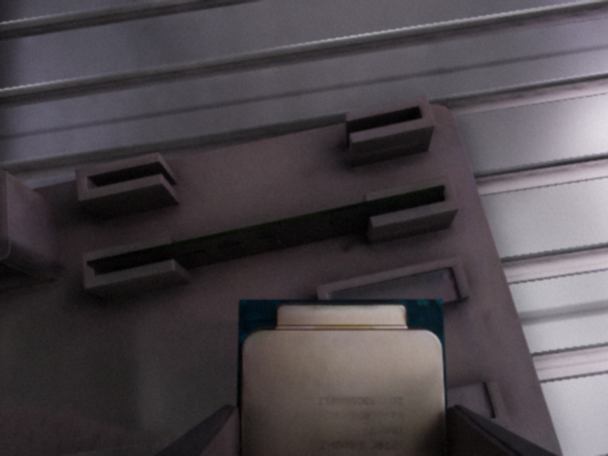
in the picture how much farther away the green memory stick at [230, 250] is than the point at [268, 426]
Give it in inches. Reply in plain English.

About 4.1 inches further away.

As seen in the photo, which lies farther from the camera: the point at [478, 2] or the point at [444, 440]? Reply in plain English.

The point at [478, 2], by depth.

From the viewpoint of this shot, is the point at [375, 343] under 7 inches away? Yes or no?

Yes.

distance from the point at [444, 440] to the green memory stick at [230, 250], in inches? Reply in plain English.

Best guess: 4.9 inches.

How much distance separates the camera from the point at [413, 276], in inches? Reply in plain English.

It's about 8.6 inches away.

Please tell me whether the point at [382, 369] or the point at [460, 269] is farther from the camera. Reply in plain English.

That's the point at [460, 269].

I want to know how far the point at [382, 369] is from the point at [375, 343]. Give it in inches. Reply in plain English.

About 0.2 inches apart.

